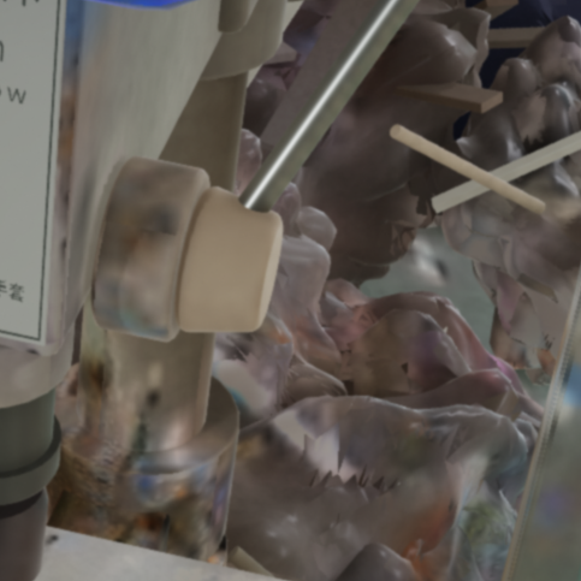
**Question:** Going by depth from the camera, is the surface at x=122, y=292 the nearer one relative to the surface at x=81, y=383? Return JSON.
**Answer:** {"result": true}

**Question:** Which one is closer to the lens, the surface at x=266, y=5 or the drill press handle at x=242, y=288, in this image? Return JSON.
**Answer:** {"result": "drill press handle at x=242, y=288"}

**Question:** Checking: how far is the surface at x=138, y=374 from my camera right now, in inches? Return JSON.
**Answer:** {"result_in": 36.3}

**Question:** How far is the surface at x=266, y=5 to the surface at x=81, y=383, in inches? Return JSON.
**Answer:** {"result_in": 9.5}

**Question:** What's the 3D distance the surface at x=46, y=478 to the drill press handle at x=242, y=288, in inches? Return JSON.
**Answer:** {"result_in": 4.0}

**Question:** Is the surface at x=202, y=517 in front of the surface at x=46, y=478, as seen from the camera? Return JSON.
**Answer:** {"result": false}

